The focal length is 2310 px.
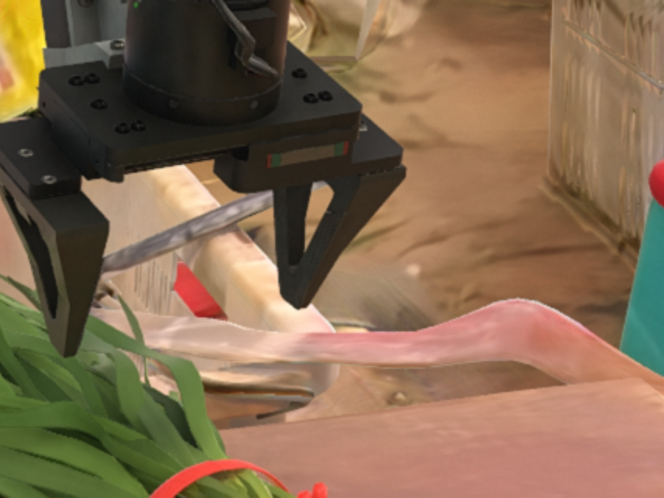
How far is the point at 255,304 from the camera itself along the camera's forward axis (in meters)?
1.271

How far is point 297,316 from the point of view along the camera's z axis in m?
1.244

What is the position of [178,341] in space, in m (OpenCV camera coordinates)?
(-0.079, 0.048, 1.188)

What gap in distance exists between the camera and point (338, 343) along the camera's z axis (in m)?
1.170

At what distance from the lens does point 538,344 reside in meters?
1.145

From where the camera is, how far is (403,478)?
1006mm

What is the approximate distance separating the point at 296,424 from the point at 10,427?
198mm

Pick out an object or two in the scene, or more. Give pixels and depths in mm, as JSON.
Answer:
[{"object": "plastic strip", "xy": [517, 330], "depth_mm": 1155}]

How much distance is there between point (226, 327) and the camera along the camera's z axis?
47.08 inches

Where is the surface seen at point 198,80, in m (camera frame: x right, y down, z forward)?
(-0.046, -0.058, 0.794)

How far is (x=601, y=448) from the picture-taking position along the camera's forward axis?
1.039 m

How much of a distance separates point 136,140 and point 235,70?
1.64 inches

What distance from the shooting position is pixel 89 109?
2.639 ft

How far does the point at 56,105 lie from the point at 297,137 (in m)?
0.086

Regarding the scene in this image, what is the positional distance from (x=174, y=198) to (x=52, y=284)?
60.3cm

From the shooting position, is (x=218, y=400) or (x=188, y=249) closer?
(x=218, y=400)

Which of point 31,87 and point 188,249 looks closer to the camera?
point 188,249

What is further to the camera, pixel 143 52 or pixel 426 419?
pixel 426 419
